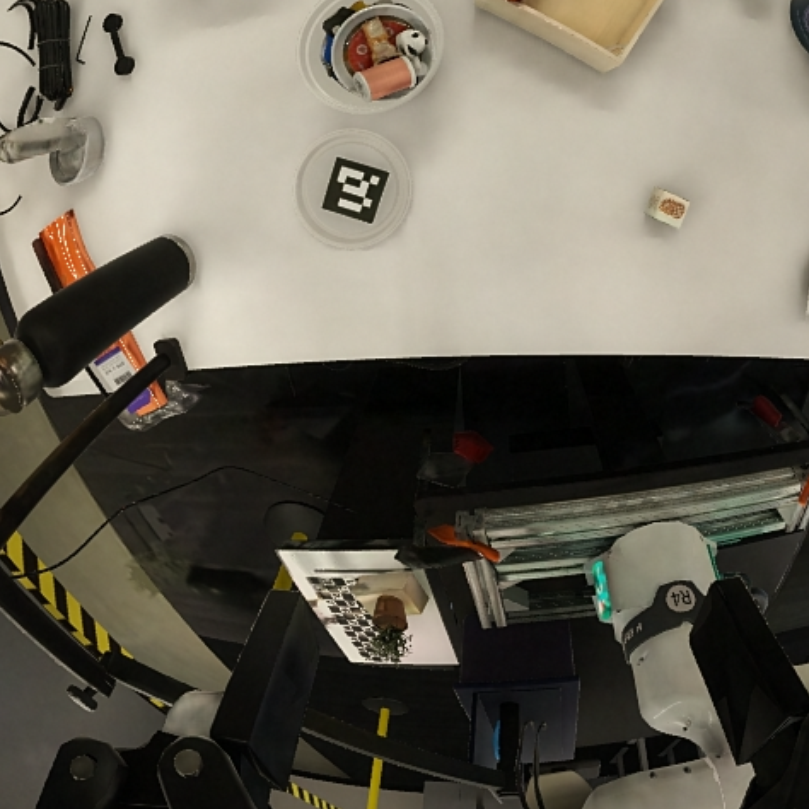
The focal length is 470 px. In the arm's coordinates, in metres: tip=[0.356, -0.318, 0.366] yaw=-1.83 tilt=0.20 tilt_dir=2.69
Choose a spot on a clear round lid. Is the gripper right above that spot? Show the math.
Clear round lid: at (347, 202)
Going straight down, the gripper lands at: (491, 228)
Error right in the picture: about -0.139 m
Error up in the picture: about 0.029 m
Picture right, in the arm's axes = (cos(yaw), sin(yaw)) = (cos(-1.83), sin(-1.83)) = (-0.256, -0.967)
Picture up, in the arm's axes = (-sin(yaw), cos(yaw)) = (0.967, -0.256)
Move = error right * picture right + error up * picture up = -0.139 * (-0.256, -0.967) + 0.029 * (0.967, -0.256) = (0.064, 0.127) m
Target = tip + move = (0.356, -0.318) + (0.064, 0.127) = (0.420, -0.191) m
Distance to move = sqrt(0.064^2 + 0.127^2) = 0.142 m
Lined up (within 0.02 m)? 0.142 >= 0.02, so no
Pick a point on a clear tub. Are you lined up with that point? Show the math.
Clear tub: at (313, 69)
Going straight down, the gripper lands at: (491, 228)
Error right in the picture: about -0.146 m
Error up in the picture: about 0.158 m
Picture right, in the arm's axes = (cos(yaw), sin(yaw)) = (cos(-1.83), sin(-1.83)) = (-0.256, -0.967)
Picture up, in the arm's axes = (-sin(yaw), cos(yaw)) = (0.967, -0.256)
Move = error right * picture right + error up * picture up = -0.146 * (-0.256, -0.967) + 0.158 * (0.967, -0.256) = (0.190, 0.101) m
Target = tip + move = (0.356, -0.318) + (0.190, 0.101) = (0.546, -0.217) m
Distance to move = sqrt(0.190^2 + 0.101^2) = 0.215 m
Lined up (within 0.02 m)? 0.215 >= 0.02, so no
